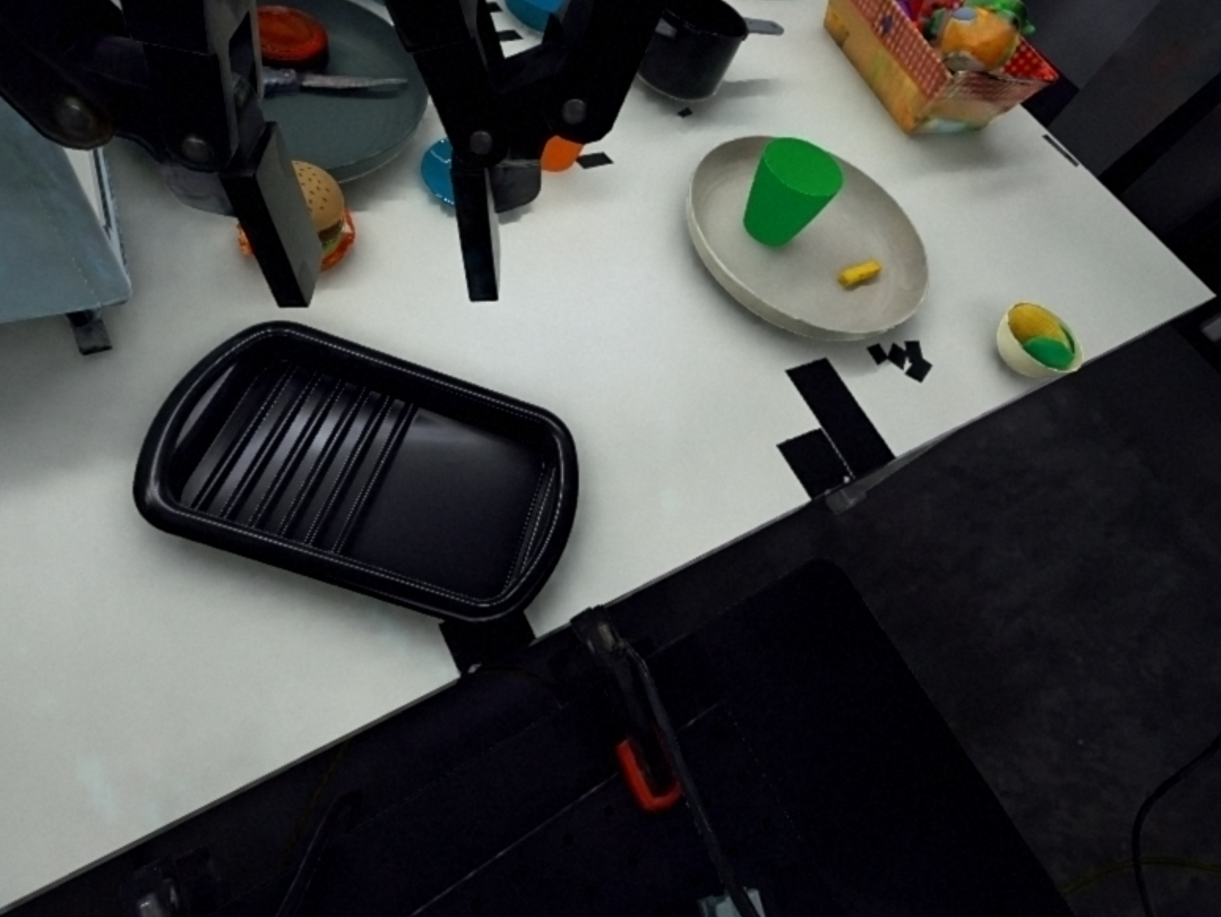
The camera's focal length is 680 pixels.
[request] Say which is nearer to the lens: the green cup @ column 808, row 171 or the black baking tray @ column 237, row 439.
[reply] The black baking tray is the nearer one.
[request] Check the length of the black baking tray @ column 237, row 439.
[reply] close to 25.7 centimeters
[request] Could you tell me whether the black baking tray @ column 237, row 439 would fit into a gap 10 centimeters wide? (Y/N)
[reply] N.
